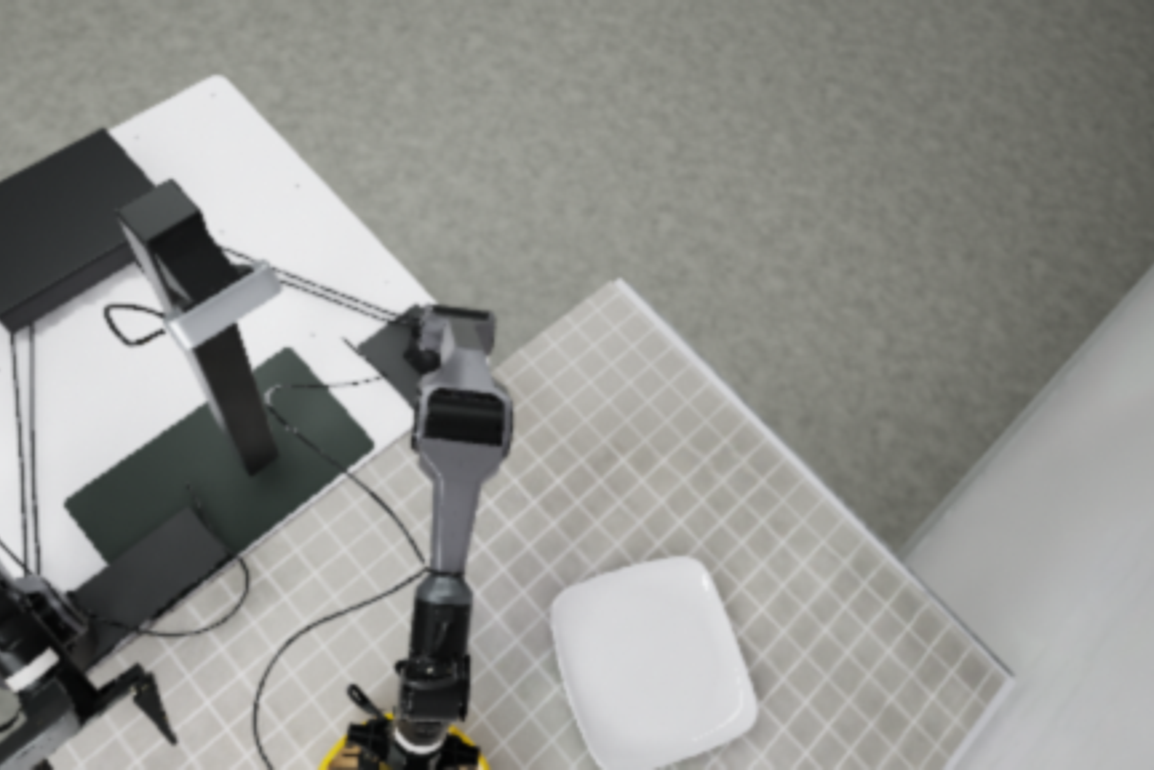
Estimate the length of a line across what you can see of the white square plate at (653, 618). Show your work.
Actual size ≈ 23.9 cm
Opposite edges: (566, 692), (734, 636)
Apparent size = sqrt((734 - 566)^2 + (692 - 636)^2) = 177 px
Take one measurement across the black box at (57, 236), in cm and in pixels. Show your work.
Actual size ≈ 19.8 cm
Opposite edges: (18, 171), (88, 288)
Apparent size = sqrt((88 - 18)^2 + (288 - 171)^2) = 136 px
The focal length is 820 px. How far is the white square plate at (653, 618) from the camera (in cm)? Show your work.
Depth = focal length * actual size / apparent size = 820 * 23.9 / 177 = 110.7 cm
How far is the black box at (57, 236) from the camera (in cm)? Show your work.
Depth = focal length * actual size / apparent size = 820 * 19.8 / 136 = 119.4 cm
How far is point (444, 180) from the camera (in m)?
2.227
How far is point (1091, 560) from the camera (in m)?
1.266
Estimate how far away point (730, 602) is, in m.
1.112
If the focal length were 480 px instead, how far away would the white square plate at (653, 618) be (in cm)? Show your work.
Depth = focal length * actual size / apparent size = 480 * 23.9 / 177 = 64.8 cm
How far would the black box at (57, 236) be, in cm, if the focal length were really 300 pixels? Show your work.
Depth = focal length * actual size / apparent size = 300 * 19.8 / 136 = 43.7 cm
